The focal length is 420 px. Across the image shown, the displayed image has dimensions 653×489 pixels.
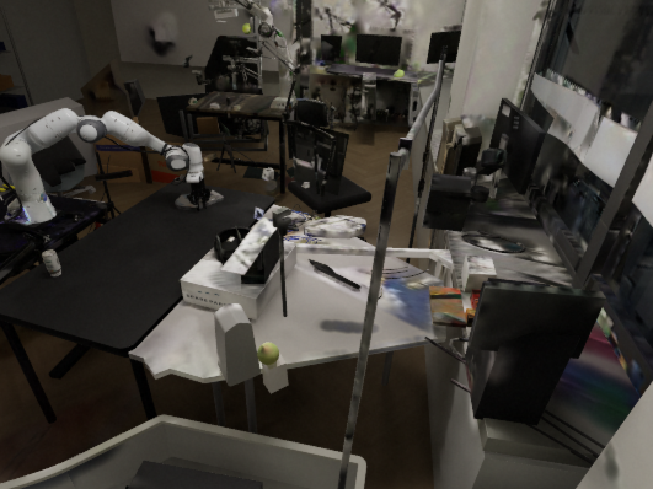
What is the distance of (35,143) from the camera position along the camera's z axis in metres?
1.907

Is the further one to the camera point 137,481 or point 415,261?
point 415,261

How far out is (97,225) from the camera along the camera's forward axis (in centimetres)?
231.5

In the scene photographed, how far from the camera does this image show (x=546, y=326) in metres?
1.017

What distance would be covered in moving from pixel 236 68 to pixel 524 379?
343.2cm

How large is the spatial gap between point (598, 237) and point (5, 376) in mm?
2870

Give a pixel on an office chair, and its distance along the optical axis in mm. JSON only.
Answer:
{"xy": [309, 150], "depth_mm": 3094}

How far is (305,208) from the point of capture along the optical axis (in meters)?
4.002

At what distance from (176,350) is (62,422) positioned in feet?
3.368

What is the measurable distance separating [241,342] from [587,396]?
3.477 ft

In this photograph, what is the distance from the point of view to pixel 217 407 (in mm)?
1915

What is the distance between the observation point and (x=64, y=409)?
2040 millimetres

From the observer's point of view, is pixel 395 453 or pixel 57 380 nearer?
pixel 395 453

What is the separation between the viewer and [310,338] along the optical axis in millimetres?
1532

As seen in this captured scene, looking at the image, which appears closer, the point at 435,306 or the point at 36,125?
the point at 435,306

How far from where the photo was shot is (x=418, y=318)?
164.9 cm

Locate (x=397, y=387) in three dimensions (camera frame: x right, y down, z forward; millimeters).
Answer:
(377, 762, 2247)

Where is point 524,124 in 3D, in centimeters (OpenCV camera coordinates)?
(100.8, -61.0, 219.4)
